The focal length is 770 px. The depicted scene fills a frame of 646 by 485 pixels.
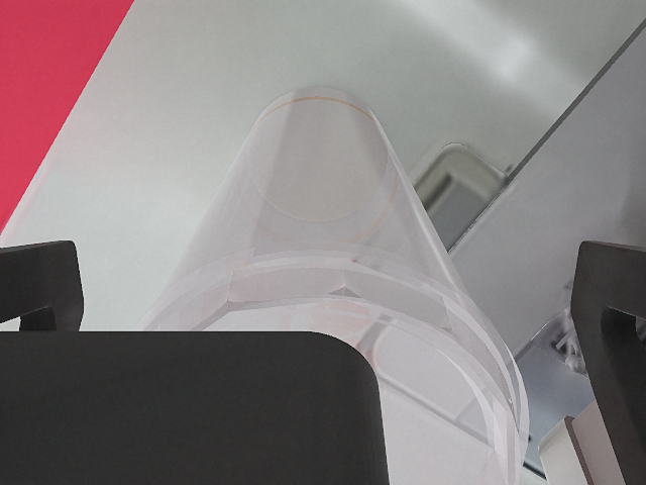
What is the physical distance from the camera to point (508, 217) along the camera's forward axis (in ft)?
1.06

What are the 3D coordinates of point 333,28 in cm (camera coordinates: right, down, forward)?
(0.4, -8.1, 29.1)

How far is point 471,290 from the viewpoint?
33.8 centimetres

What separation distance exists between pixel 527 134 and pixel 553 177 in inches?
0.86

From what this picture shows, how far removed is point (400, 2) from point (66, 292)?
0.20m

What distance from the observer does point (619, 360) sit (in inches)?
4.81

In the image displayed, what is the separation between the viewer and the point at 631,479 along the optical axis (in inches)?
4.56

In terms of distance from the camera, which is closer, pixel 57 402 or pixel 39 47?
pixel 57 402

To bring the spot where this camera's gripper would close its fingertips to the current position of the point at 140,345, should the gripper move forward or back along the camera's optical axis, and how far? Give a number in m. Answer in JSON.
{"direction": "back", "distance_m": 0.083}

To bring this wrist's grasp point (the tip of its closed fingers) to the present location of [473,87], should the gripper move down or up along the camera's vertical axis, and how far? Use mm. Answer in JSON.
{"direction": "up", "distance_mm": 66}

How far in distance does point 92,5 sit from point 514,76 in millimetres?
163

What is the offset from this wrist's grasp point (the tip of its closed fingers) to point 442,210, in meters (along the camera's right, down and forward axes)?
(0.049, -0.019, 0.182)

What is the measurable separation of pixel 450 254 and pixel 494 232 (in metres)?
0.02

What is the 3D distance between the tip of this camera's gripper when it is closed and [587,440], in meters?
0.17

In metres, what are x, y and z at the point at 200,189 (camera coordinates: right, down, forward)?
(-0.051, -0.022, 0.318)

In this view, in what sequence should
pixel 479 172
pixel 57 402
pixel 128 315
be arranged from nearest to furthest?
pixel 57 402
pixel 479 172
pixel 128 315

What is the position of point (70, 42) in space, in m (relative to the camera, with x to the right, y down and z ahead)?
(-0.096, -0.076, 0.292)

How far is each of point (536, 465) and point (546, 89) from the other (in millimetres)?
188

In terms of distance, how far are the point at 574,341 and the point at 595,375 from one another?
0.22m

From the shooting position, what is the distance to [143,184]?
1.040 ft

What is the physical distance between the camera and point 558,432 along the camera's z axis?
11.03 inches

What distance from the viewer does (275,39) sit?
0.29 m

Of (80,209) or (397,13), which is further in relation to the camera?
(80,209)

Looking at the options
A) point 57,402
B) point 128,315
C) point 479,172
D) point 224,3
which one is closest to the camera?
point 57,402

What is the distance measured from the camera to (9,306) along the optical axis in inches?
4.31

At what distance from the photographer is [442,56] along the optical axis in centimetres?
29.5

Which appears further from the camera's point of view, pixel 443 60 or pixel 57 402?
pixel 443 60
